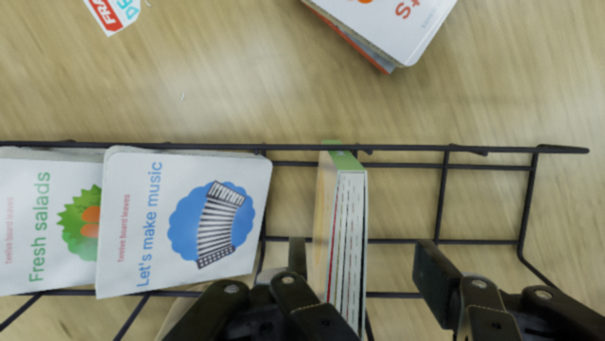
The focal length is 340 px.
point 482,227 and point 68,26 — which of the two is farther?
point 482,227

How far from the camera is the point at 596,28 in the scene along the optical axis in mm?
236

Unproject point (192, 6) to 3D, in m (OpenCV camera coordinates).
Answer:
(-0.073, -0.109, 0.228)

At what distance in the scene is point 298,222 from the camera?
0.864ft

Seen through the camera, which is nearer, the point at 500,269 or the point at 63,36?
the point at 63,36

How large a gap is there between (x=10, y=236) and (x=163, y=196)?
0.08 meters

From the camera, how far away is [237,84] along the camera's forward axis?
240 mm

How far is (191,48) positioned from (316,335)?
210 millimetres

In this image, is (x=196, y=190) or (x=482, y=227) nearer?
(x=196, y=190)

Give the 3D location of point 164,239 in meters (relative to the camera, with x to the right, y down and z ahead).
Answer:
(-0.084, 0.042, 0.209)

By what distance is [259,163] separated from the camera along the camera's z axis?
229mm

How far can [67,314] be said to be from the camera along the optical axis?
0.28m

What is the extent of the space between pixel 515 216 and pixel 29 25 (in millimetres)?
374

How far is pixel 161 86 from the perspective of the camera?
0.24 m

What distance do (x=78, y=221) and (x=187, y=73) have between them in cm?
11.6

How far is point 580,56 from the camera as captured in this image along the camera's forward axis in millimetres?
239

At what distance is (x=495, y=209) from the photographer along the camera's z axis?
26.4 centimetres
